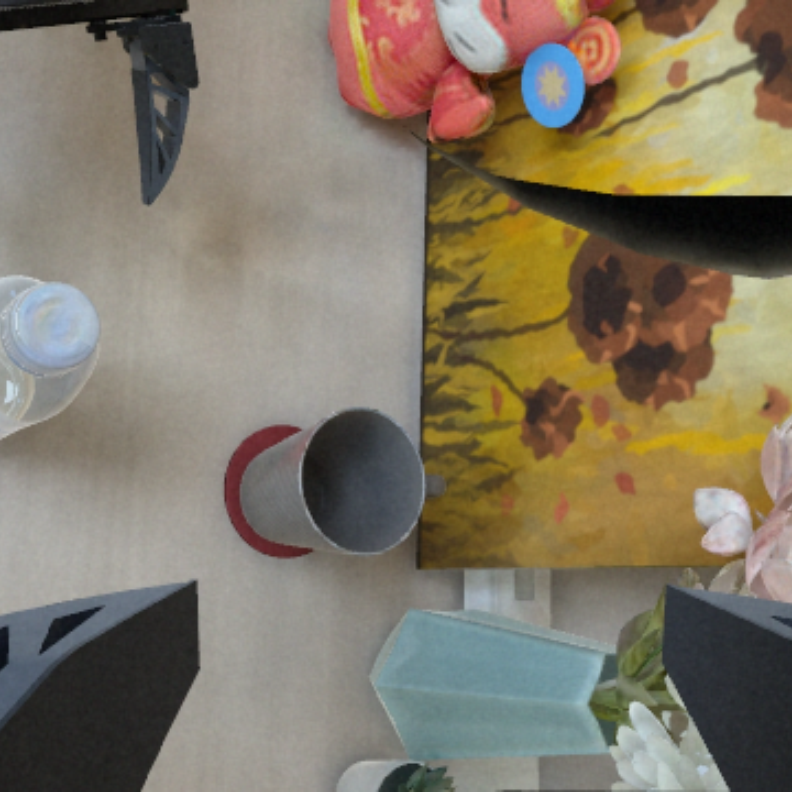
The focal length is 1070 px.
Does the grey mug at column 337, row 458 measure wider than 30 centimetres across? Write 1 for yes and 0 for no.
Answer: 0
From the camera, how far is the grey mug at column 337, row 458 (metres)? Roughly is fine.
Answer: 0.70 metres.
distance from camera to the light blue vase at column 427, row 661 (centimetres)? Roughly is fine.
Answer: 67 centimetres.
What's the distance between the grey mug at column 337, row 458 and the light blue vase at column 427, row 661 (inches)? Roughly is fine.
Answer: 6 inches.
